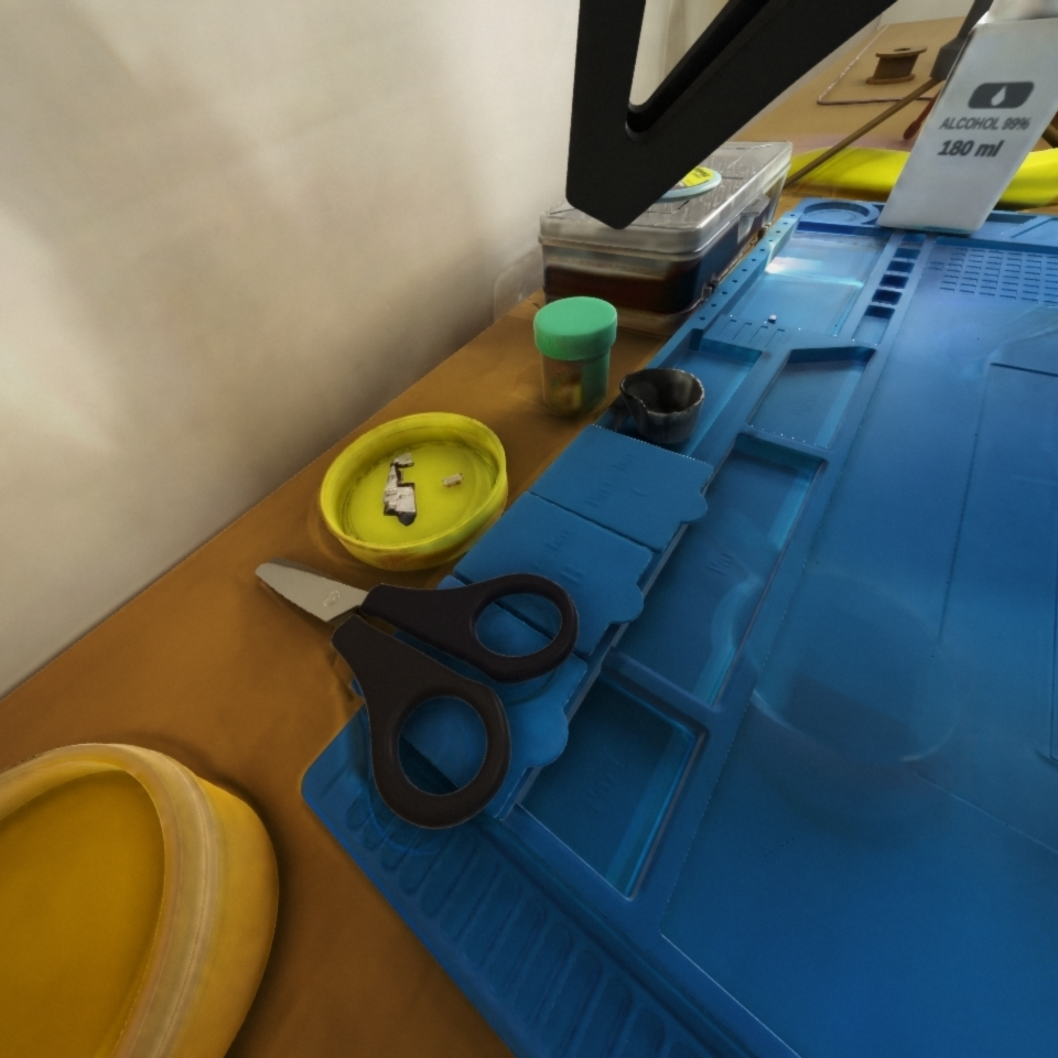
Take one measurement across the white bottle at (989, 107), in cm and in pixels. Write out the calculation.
Real size ≈ 5.4 cm
Opposite edges: (946, 79), (1038, 139)
Size in the image = √((1038 - 946)² + (139 - 79)²) = 110 px
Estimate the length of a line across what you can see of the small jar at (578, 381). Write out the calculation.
Real size ≈ 3.0 cm
Opposite edges: (542, 384), (608, 380)
Size in the image = √((608 - 542)² + (384 - 380)²) = 66 px
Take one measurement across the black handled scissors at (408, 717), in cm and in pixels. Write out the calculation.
Real size ≈ 5.5 cm
Opposite edges: (402, 818), (418, 588)
Size in the image = √((418 - 402)² + (818 - 588)²) = 231 px
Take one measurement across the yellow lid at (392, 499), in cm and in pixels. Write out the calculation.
Real size ≈ 7.0 cm
Opposite edges: (324, 522), (505, 462)
Size in the image = √((505 - 324)² + (522 - 462)²) = 191 px
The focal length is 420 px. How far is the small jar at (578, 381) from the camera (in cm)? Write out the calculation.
Depth = focal length × real size / size in the image = 420 × 3.0 / 66 = 19.1 cm
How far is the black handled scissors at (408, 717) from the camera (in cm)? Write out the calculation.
Depth = focal length × real size / size in the image = 420 × 5.5 / 231 = 10.0 cm
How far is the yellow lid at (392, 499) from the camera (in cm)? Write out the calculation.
Depth = focal length × real size / size in the image = 420 × 7.0 / 191 = 15.4 cm
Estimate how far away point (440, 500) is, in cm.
16.9
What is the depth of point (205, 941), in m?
0.071
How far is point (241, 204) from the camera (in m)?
0.146
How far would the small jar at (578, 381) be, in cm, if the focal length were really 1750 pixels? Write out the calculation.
Depth = focal length × real size / size in the image = 1750 × 3.0 / 66 = 79.5 cm
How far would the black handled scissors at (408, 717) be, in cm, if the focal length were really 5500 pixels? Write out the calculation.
Depth = focal length × real size / size in the image = 5500 × 5.5 / 231 = 131.0 cm
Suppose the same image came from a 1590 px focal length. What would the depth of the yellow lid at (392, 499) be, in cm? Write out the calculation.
Depth = focal length × real size / size in the image = 1590 × 7.0 / 191 = 58.3 cm
